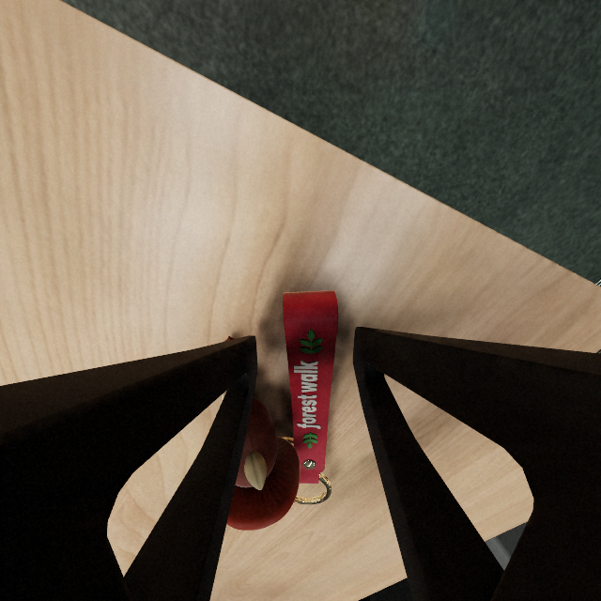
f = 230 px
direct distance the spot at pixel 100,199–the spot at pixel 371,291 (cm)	8.5
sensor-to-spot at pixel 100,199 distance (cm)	6.5
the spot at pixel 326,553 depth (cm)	19.7
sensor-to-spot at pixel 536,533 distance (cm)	2.1
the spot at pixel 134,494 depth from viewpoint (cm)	14.7
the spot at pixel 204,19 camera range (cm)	49.1
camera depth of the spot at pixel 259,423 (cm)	8.4
